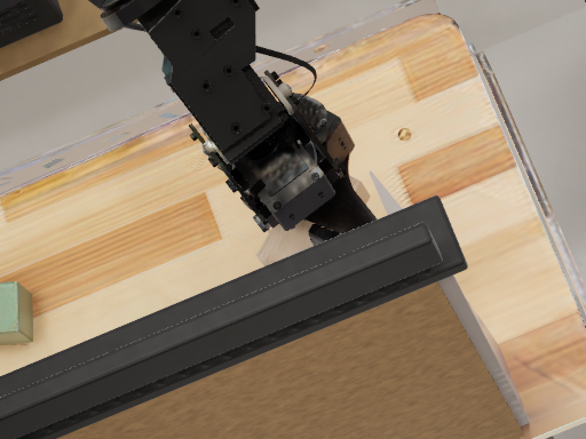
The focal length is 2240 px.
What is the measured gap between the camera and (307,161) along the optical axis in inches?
40.77

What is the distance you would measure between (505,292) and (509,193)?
5.8 cm

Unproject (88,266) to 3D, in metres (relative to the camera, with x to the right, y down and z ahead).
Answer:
(-0.119, 0.028, 1.310)

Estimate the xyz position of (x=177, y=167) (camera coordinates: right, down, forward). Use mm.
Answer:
(-68, -31, 1316)

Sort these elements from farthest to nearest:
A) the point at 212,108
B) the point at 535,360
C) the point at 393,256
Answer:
1. the point at 535,360
2. the point at 212,108
3. the point at 393,256

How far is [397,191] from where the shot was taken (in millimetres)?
1285

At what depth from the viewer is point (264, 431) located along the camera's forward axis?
1.03m

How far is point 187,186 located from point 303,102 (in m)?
0.24

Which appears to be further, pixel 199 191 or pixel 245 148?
pixel 199 191

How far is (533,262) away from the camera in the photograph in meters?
1.26

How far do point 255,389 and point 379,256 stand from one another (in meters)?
0.12

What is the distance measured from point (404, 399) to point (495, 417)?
116 mm

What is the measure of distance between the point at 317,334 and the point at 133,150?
43.0cm

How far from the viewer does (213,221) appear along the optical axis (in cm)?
130.3

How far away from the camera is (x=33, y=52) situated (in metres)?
1.76

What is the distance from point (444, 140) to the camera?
1288mm

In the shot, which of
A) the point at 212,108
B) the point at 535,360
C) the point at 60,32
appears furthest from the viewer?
the point at 60,32

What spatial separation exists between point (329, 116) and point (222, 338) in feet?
0.76

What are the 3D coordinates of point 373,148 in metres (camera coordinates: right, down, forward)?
(0.047, -0.041, 1.295)

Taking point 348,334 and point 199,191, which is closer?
point 348,334

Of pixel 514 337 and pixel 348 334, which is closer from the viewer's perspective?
pixel 348 334

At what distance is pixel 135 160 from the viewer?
1.32 meters

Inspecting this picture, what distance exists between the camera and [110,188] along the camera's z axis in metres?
1.32
